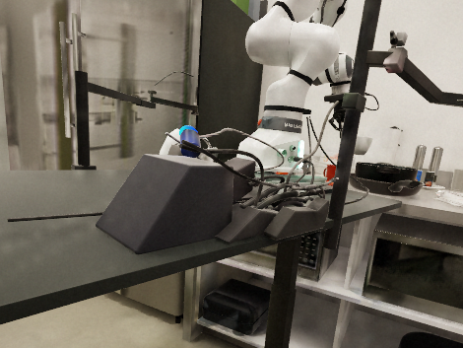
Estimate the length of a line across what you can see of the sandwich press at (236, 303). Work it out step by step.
Real size ≈ 27.6 cm
Opposite edges: (228, 328), (244, 281)
Size in the image = √((244 − 228)² + (328 − 281)²) = 50 px
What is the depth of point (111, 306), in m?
1.869
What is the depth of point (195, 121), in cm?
151.0
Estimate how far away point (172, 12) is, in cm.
138.6
